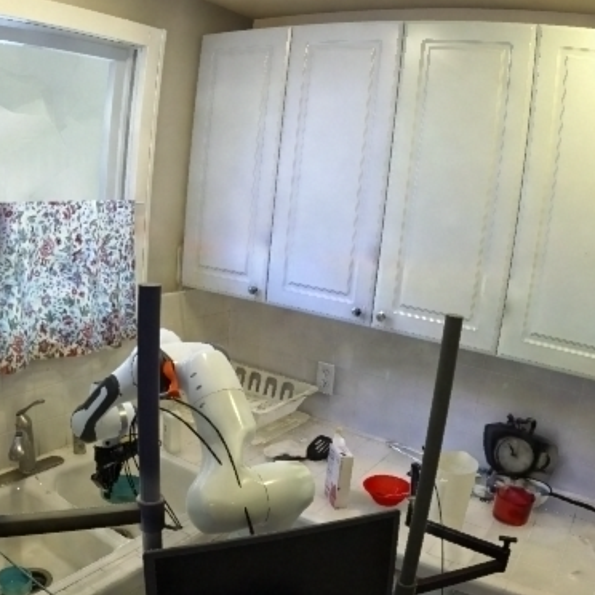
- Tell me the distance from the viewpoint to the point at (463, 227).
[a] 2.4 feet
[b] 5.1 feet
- b
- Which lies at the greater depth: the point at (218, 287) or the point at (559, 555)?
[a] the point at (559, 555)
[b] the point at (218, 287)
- b
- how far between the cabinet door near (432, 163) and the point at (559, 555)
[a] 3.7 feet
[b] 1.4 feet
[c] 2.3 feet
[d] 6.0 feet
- a
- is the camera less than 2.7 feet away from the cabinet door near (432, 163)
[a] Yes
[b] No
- b
